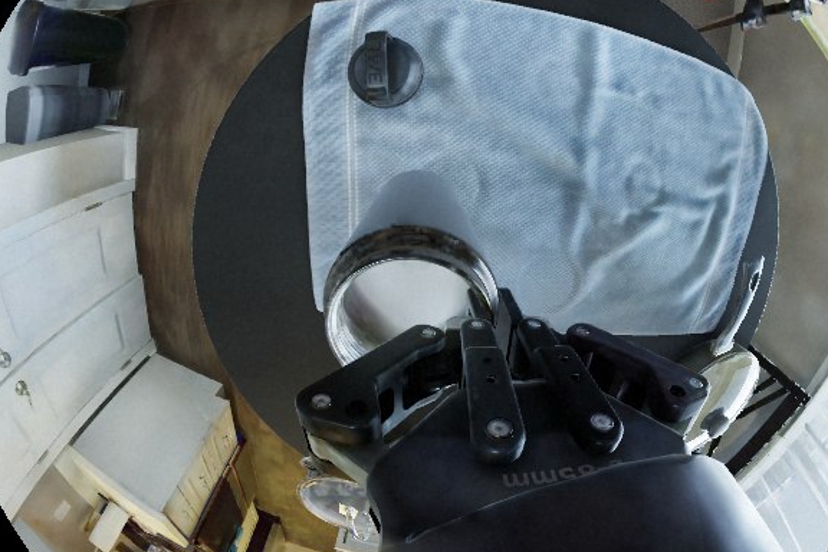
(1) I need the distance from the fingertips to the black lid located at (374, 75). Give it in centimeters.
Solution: 22.4 cm.
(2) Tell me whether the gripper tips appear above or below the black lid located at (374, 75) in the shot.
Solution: Below.
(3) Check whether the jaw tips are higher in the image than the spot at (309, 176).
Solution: No.
